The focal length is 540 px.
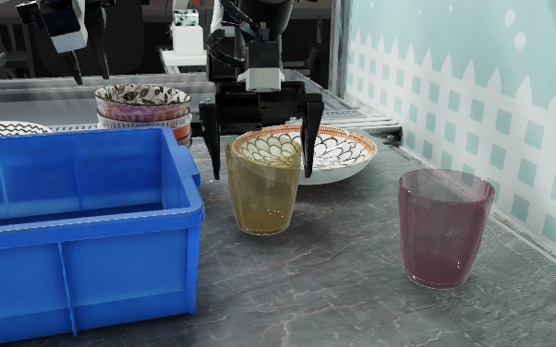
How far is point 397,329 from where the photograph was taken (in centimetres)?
43.6

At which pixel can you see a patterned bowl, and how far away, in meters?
[148,99], 0.729 meters

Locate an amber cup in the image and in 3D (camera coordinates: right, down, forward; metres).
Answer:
(274, 165), at (-0.003, -0.008, 0.546)

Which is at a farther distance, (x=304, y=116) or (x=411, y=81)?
(x=411, y=81)

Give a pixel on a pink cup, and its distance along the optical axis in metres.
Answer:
[441,206], 0.452 metres

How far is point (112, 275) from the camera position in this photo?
420 millimetres

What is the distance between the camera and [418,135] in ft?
3.121

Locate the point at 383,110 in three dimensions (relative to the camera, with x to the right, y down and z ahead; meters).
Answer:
(0.210, -0.126, 1.076)

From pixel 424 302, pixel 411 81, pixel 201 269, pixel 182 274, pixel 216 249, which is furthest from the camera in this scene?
pixel 411 81

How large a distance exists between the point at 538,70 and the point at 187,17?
1149 millimetres

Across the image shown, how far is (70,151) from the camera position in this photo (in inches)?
23.23

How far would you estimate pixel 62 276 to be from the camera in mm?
408

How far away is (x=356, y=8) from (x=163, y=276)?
89.3 cm

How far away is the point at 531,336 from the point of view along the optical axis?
431 millimetres

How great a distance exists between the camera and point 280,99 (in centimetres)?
59.6

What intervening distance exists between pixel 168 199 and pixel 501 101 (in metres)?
0.462

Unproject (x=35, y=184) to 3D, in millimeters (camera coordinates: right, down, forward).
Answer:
(-264, 12, 589)

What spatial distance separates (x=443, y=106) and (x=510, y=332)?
19.55 inches

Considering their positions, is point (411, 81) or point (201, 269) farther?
point (411, 81)

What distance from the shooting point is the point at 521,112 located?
27.25 inches
